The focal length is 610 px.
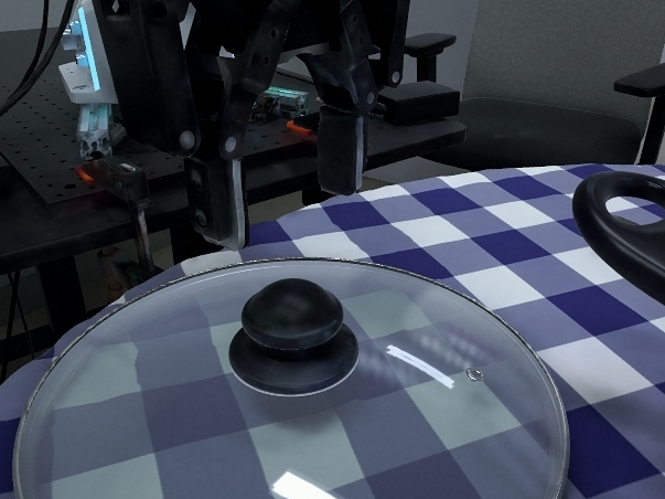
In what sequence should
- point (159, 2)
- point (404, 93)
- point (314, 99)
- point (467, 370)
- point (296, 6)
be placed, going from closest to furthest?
point (159, 2) < point (296, 6) < point (467, 370) < point (404, 93) < point (314, 99)

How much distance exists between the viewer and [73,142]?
0.587 meters

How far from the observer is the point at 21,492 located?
9.28 inches

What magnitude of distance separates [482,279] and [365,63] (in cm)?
19.6

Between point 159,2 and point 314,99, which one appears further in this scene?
point 314,99

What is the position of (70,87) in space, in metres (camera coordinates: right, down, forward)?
(-0.257, -0.158, 0.600)

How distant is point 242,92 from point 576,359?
23.1 cm

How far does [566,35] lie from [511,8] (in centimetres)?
15.4

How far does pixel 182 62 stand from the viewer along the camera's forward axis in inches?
7.25

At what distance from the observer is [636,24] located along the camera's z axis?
1.403m

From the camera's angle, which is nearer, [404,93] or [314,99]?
[404,93]

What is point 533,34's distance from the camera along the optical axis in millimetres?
1537

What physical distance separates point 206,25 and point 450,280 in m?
0.242

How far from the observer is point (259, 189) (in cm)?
52.9

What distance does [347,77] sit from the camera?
250 millimetres

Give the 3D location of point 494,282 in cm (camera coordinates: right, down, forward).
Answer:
(10.5, 2.1, 39.9)

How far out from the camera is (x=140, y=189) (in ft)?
1.429
